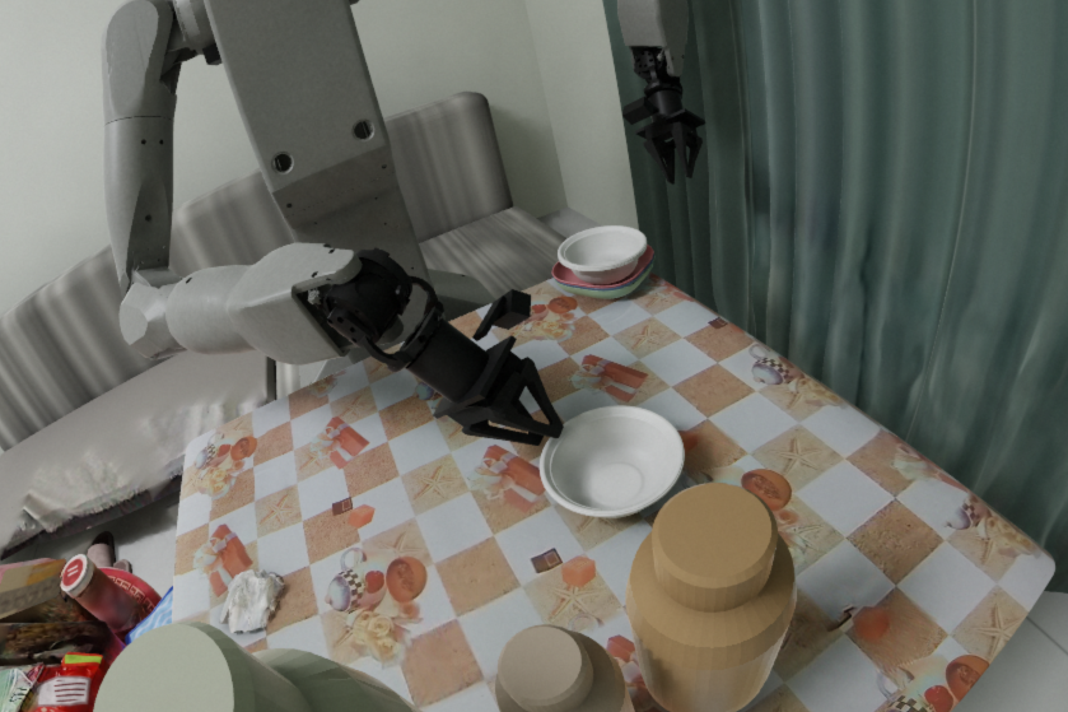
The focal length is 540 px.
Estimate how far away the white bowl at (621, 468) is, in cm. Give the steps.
Actual span ≈ 13.5 cm
Edges: (539, 461), (683, 461)
Span in the image = 683 − 539 = 144 px
Distance = focal length × actual span ÷ span in the image = 540 × 13.5 ÷ 144 = 50.6 cm
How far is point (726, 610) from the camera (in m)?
0.21
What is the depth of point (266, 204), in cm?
169.3
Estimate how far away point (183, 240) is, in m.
1.59
